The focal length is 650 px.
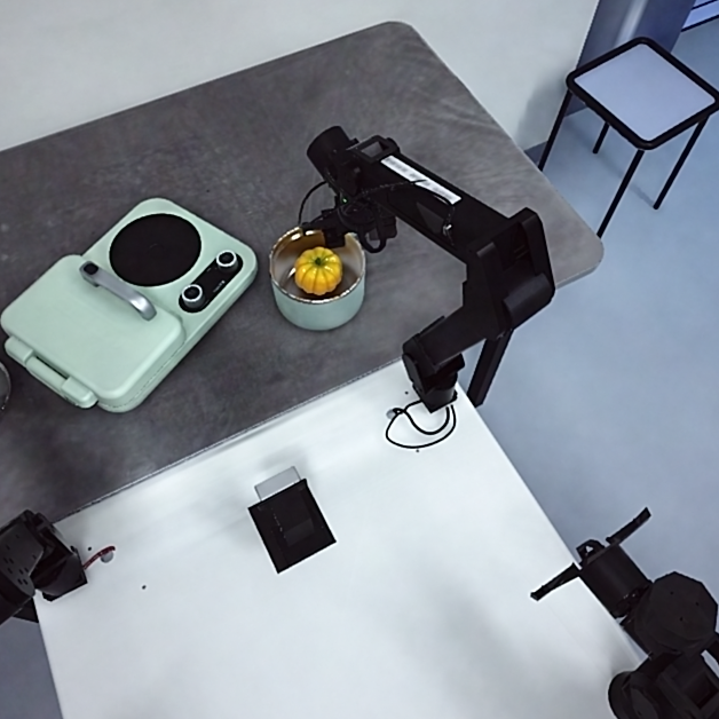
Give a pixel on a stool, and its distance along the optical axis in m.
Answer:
[637, 101], 1.803 m

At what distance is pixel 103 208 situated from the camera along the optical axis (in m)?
1.23

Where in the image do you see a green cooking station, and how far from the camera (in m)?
(71, 342), 0.995 m

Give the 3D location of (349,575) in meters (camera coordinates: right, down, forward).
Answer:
(-0.013, 0.301, 0.913)

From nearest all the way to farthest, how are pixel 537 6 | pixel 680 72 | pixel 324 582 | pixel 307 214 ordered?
pixel 324 582 < pixel 307 214 < pixel 537 6 < pixel 680 72

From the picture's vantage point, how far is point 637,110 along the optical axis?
5.859 feet

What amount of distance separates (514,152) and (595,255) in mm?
282

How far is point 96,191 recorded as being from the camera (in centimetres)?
124.9

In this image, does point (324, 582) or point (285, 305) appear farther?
point (285, 305)

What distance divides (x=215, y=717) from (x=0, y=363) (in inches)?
25.40

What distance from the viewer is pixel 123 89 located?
1.32 m

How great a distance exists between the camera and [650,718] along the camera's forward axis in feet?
2.30

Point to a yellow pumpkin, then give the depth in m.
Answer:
(322,269), 1.096 m

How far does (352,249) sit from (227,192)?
31.3 cm

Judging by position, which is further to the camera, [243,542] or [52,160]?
[52,160]

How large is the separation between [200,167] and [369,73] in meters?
0.43

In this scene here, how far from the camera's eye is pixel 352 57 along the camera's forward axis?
1431 millimetres

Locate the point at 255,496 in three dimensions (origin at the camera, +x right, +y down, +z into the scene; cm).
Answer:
(-15.4, 20.3, 97.1)

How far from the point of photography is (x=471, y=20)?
5.313 feet

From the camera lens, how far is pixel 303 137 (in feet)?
4.32
